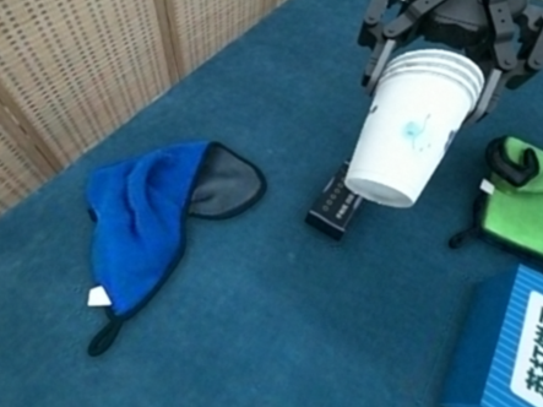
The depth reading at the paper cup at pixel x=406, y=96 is 21 cm.
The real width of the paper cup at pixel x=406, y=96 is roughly 6 cm.
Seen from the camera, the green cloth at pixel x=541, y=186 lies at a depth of 40 cm.
